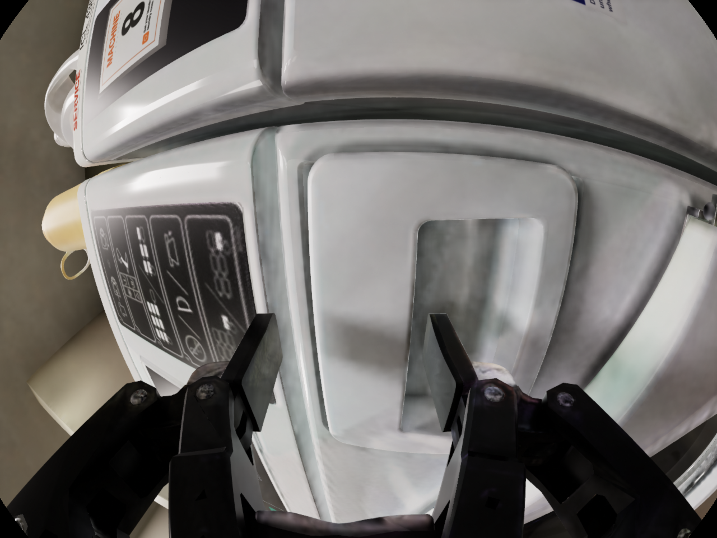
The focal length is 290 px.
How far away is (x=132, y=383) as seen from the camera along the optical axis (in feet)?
0.188

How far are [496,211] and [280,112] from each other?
0.386 feet

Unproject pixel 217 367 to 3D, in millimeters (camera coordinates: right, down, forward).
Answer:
(-41, 29, 75)

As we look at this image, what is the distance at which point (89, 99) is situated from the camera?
134 millimetres

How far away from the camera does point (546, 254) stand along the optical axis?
8.4 centimetres

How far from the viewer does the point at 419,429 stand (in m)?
0.127

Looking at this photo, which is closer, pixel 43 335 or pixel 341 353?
pixel 341 353

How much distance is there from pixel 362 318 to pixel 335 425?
0.069 meters

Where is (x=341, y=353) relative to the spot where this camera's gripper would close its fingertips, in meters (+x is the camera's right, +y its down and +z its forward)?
(-0.004, 0.009, 0.003)

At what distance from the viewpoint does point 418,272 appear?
122 mm

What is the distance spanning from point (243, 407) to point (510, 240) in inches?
4.07

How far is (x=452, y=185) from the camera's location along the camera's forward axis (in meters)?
0.084

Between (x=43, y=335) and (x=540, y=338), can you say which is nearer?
(x=540, y=338)

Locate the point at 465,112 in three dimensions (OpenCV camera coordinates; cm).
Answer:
(5.5, -8.0, 12.9)

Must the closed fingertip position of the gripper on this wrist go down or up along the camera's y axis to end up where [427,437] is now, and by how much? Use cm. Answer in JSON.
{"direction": "down", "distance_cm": 5.8}

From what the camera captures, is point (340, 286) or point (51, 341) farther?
point (51, 341)

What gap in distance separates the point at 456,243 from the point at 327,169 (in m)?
0.059

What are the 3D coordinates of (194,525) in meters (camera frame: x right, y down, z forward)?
(-0.024, 0.038, 0.026)

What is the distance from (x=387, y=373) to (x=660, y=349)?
116 mm

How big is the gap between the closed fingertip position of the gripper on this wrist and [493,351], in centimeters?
6.1

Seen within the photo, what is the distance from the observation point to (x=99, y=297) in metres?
1.286

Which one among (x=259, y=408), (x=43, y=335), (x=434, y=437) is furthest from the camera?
(x=43, y=335)

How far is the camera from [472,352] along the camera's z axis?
0.406 feet

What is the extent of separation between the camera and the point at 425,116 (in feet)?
0.494

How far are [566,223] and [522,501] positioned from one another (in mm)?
84

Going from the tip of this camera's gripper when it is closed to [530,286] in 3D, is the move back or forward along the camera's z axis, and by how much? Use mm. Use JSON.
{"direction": "back", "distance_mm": 18}

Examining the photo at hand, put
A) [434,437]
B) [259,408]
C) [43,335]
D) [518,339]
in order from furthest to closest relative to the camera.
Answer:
[43,335], [434,437], [518,339], [259,408]
